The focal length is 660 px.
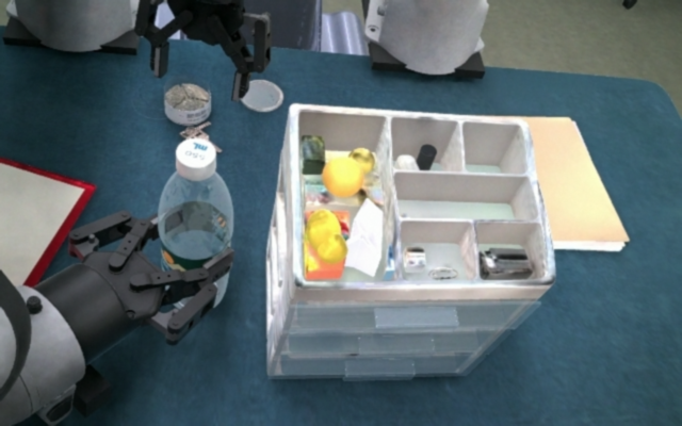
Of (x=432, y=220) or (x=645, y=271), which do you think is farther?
(x=645, y=271)

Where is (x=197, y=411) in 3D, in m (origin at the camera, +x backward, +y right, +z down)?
(-0.625, -0.137, 0.189)

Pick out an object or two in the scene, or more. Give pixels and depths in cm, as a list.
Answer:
- round clear container (185, 77): 85.1 cm

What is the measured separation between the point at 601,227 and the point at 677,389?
0.215 m

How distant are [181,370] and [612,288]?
513mm

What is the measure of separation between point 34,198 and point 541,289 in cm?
54.8

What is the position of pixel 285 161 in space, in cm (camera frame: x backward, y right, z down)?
(-56.4, -4.8, -4.5)

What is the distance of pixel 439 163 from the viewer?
2.018 ft

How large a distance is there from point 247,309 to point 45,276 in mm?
213

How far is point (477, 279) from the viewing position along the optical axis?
20.41 inches

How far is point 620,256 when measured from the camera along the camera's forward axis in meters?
0.829

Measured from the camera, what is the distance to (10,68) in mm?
851

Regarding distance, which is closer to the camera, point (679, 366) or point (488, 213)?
point (488, 213)

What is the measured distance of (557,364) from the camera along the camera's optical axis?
2.361 feet

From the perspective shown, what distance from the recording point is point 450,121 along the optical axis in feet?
1.869

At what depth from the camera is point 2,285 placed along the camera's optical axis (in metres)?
0.361

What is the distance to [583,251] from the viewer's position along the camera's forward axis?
823mm

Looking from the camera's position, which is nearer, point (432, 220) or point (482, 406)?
point (432, 220)
